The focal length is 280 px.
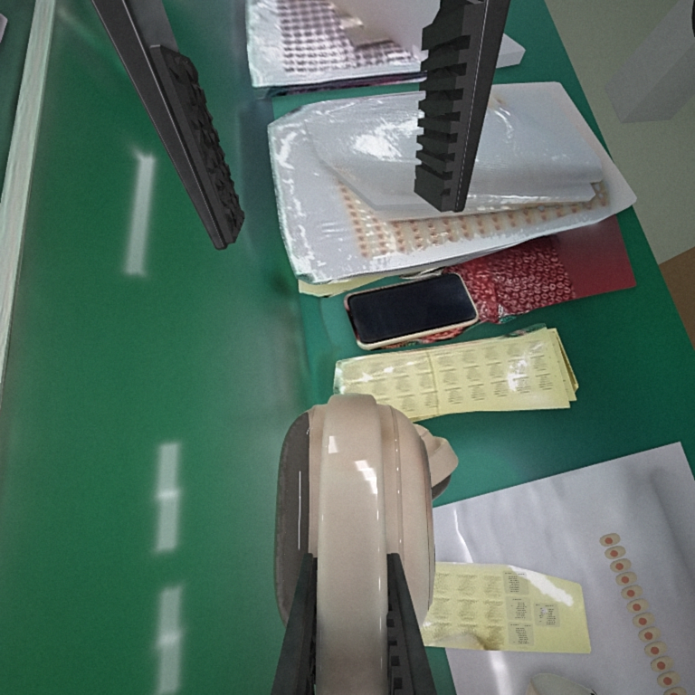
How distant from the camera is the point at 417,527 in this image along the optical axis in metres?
0.120

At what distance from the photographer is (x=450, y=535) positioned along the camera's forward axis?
31.9 centimetres

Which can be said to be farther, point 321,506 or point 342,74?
point 342,74

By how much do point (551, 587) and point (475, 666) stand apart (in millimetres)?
114

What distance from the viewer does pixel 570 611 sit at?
11.73 inches

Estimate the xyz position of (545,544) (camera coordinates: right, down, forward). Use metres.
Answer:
(0.224, 0.223, 0.317)

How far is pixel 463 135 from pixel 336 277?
1.054ft

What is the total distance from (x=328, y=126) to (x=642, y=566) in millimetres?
688

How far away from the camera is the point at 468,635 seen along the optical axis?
0.292m

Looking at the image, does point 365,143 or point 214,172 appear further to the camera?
point 365,143

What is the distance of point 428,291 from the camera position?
381mm

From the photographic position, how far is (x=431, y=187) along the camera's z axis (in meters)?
0.083

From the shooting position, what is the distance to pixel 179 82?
0.058m

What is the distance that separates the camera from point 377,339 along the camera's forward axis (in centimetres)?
36.4

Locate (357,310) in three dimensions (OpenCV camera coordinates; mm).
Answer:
(14, -49, 374)

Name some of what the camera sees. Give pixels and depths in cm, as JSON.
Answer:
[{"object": "black phone", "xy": [422, 302], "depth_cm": 37.7}, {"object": "yellow label sheet", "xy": [463, 598], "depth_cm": 30.0}, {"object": "red plastic packaging", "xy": [498, 297], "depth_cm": 39.4}]

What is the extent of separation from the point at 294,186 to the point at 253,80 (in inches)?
9.63
